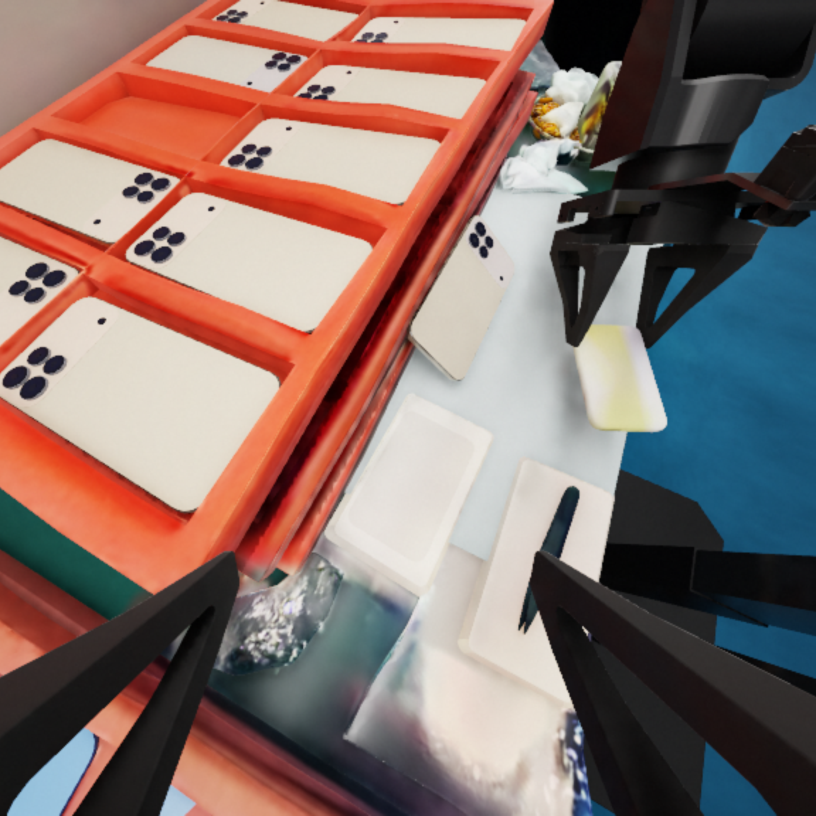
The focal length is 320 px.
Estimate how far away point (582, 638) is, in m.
0.083
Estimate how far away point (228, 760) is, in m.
0.177
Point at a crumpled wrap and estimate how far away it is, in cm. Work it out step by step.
Location: (269, 643)
Endpoints: (245, 595), (308, 641)
Size in pixels = sqrt((308 - 245)^2 + (641 - 595)^2) = 78 px
Real size: about 5.8 cm
Depth = focal length * real size / size in pixels = 320 * 5.8 / 78 = 23.8 cm
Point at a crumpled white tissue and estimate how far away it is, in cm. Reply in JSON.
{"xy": [544, 157], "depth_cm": 42.7}
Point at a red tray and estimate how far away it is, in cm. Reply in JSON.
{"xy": [47, 605], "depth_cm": 23.1}
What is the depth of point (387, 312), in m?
0.240
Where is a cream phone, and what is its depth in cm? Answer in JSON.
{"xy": [296, 274], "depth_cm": 19.6}
